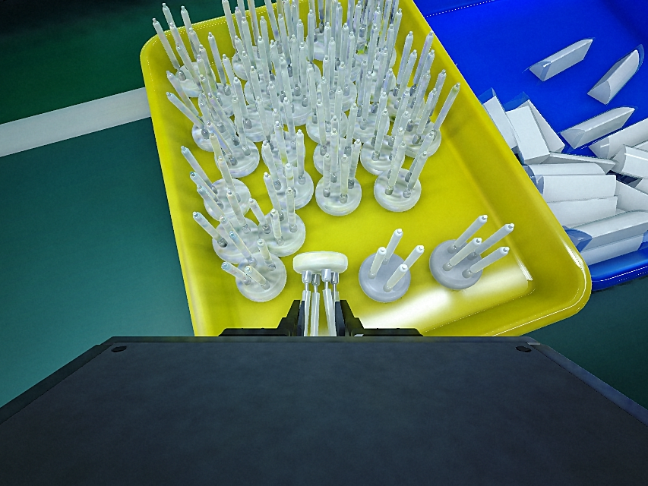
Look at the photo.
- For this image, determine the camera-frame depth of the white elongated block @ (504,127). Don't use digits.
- Two hundred ninety millimetres.
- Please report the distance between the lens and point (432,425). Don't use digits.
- Seventy-one millimetres.
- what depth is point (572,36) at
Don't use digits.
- Three hundred forty-five millimetres.
